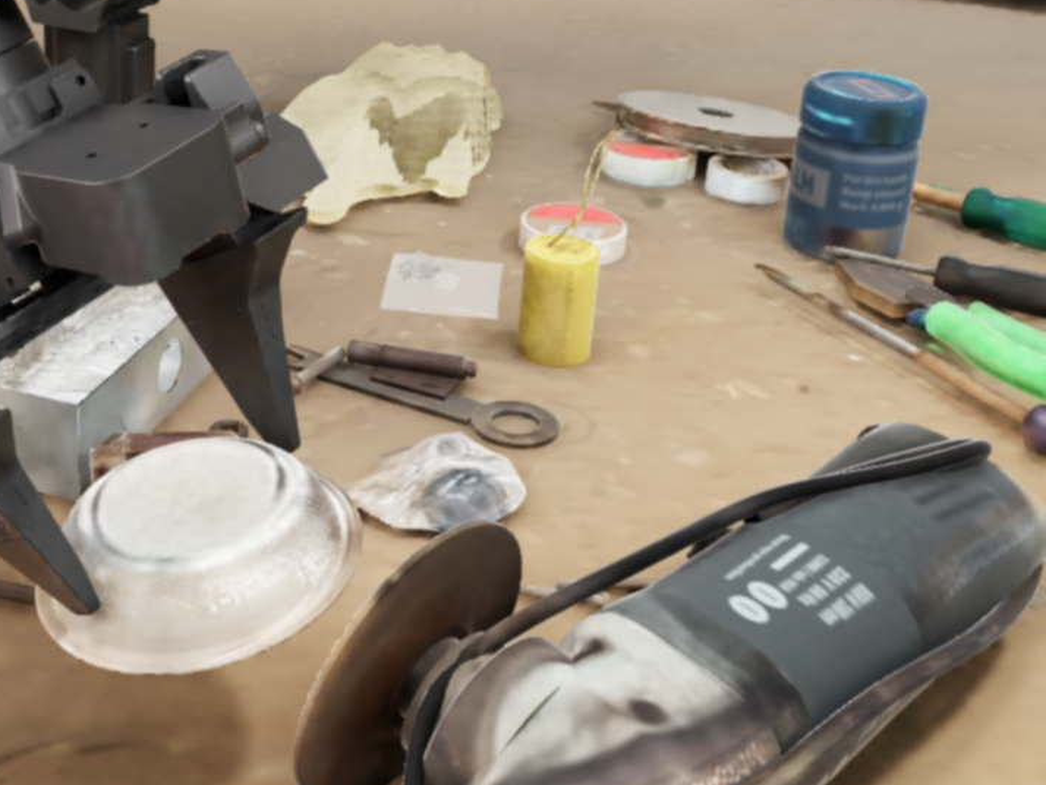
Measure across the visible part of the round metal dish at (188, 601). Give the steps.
Actual size: about 10.5 cm
Edges: (36, 608), (354, 502)
Size in pixels = sqrt((354 - 36)^2 + (608 - 502)^2) = 335 px
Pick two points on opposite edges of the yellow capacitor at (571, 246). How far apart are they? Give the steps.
Actual size: about 3.3 cm
Edges: (530, 240), (598, 250)
Size in pixels = sqrt((598 - 530)^2 + (250 - 240)^2) = 69 px
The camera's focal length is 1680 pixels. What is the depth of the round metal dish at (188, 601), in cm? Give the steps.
Distance = focal length * actual size / size in pixels = 1680 * 10.5 / 335 = 52.7 cm
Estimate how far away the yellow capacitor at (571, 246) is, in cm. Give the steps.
Distance = focal length * actual size / size in pixels = 1680 * 3.3 / 69 = 80.3 cm
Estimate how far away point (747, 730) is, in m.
0.46
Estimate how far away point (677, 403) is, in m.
0.78
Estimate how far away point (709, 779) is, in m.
0.45
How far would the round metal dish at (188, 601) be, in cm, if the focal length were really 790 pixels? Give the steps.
Distance = focal length * actual size / size in pixels = 790 * 10.5 / 335 = 24.8 cm
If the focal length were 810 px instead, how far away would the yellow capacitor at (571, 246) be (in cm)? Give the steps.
Distance = focal length * actual size / size in pixels = 810 * 3.3 / 69 = 38.7 cm
